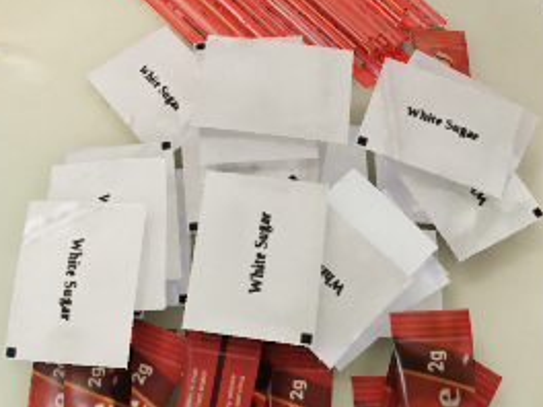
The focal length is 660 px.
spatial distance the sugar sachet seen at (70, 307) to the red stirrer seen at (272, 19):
15.9 centimetres
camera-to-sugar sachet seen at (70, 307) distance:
20.8 centimetres
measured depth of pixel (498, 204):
24.1 centimetres
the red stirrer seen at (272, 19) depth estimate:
29.1 centimetres
